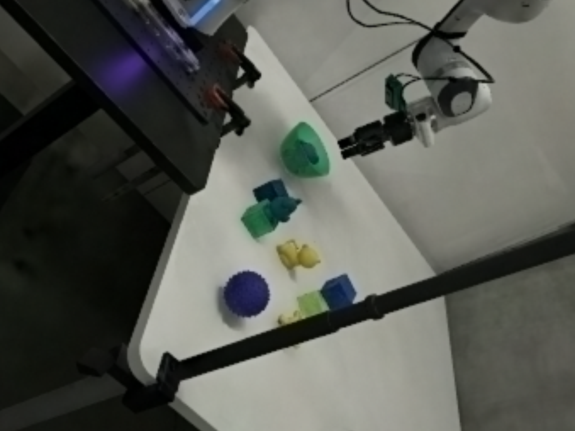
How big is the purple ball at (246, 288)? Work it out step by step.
Physical size ≈ 8.1 cm
Edges: (246, 271), (246, 317)
Size in pixels = 317 - 271 = 46 px
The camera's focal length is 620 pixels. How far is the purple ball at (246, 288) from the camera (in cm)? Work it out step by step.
Depth = focal length × physical size / size in pixels = 620 × 8.1 / 46 = 109.2 cm
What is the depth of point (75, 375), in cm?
173.7
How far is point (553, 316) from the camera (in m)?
1.93
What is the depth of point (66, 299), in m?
1.82
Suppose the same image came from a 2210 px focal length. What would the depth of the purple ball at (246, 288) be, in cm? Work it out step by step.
Depth = focal length × physical size / size in pixels = 2210 × 8.1 / 46 = 389.2 cm
